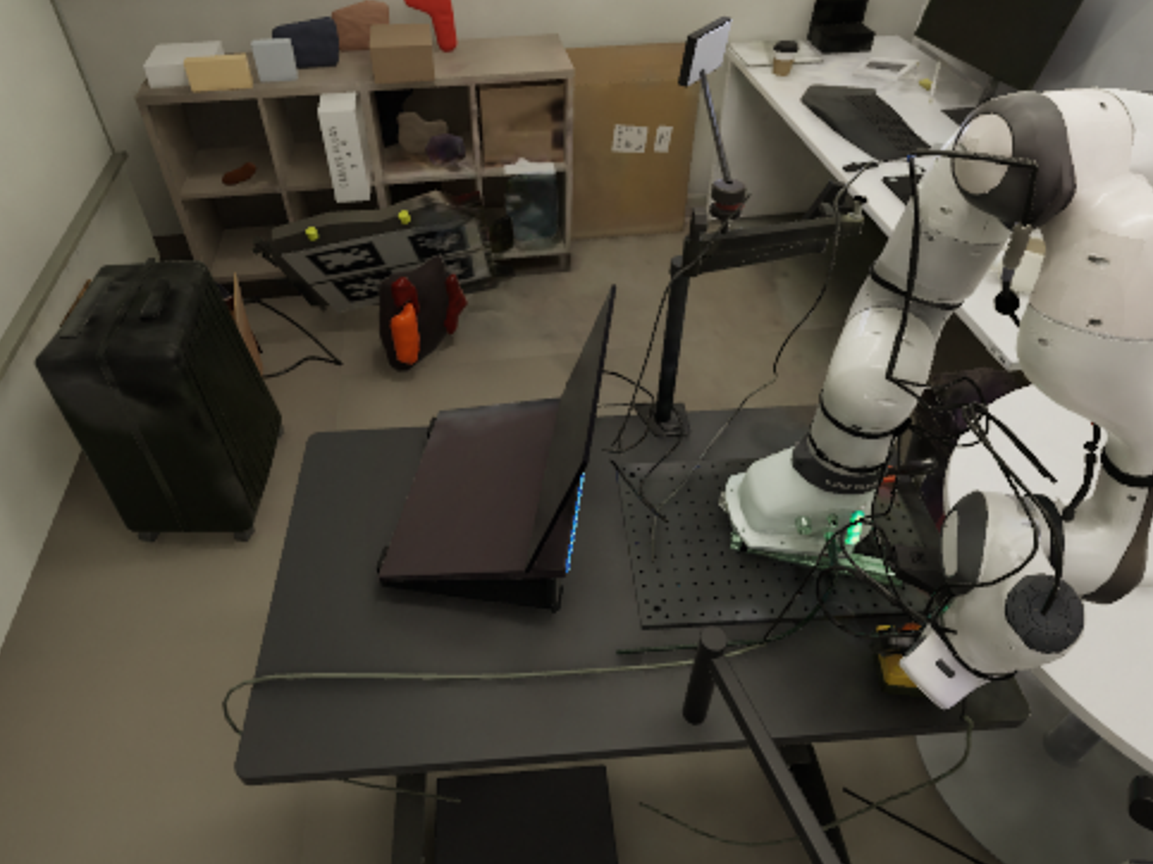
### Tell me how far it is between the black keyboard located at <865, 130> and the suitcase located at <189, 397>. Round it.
approximately 7 ft

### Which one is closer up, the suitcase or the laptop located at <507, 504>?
the laptop

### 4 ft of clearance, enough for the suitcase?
yes

